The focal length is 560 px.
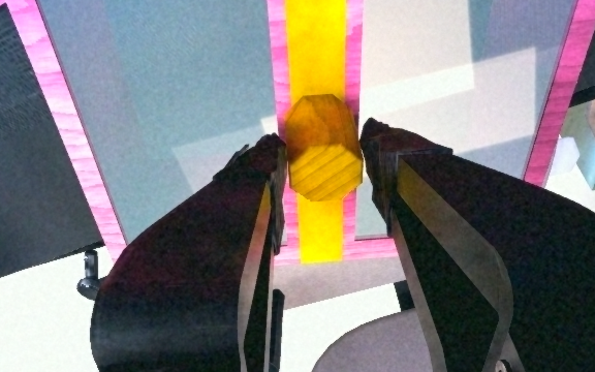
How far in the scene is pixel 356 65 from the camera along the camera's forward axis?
5.47 inches

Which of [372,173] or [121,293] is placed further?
[372,173]

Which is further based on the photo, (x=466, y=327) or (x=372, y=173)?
(x=372, y=173)

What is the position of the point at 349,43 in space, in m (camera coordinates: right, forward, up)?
(0.013, 0.135, 0.034)

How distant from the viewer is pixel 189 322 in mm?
74

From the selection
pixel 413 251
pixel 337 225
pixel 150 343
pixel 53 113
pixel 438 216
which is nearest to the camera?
pixel 150 343

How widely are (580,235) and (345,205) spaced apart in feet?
0.315

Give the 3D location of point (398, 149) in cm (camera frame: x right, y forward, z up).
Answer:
(2.2, 12.3, 0.8)

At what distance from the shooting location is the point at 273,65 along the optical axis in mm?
138

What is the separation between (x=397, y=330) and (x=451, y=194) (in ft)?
2.764

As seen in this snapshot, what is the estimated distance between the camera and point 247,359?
4.29 inches

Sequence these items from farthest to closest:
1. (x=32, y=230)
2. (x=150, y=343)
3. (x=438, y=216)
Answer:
(x=32, y=230) → (x=438, y=216) → (x=150, y=343)

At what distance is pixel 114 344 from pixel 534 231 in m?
0.061

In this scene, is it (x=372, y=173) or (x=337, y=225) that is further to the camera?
(x=337, y=225)

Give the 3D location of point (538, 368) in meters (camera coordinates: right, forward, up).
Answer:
(0.031, 0.072, -0.024)

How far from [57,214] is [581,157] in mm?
929

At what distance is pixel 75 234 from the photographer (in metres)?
0.351

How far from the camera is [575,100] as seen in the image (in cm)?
29.5

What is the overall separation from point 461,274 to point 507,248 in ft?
0.137

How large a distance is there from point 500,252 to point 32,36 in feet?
0.368

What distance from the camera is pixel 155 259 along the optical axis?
0.084 m

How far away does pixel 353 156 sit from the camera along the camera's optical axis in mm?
130

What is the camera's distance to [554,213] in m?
0.086
